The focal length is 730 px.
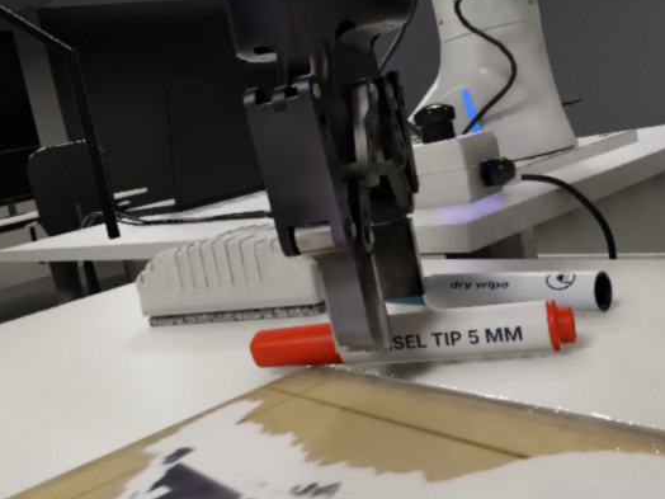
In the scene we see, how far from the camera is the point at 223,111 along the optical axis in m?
1.376

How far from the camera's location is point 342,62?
0.916ft

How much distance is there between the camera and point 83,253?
1074 millimetres

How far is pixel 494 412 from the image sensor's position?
24.5 cm

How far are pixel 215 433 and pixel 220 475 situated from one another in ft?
0.123

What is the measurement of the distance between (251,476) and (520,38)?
2.162ft

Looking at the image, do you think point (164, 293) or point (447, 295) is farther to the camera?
point (164, 293)

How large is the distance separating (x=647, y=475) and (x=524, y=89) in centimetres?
64.4

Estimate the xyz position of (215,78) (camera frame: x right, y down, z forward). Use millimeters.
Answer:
(-218, -319, 1343)

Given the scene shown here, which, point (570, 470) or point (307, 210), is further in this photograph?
point (307, 210)

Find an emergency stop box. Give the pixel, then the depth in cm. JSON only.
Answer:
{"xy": [439, 166], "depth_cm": 64.1}

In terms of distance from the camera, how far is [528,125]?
0.781m

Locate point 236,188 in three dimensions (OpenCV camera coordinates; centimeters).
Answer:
(-19.1, -12.1, 144.5)

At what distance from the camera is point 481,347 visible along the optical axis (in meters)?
0.296

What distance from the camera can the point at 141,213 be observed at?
148.2 centimetres

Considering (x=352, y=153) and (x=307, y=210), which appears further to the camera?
(x=352, y=153)

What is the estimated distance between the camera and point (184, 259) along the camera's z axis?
46.6cm

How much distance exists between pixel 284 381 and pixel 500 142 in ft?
1.747
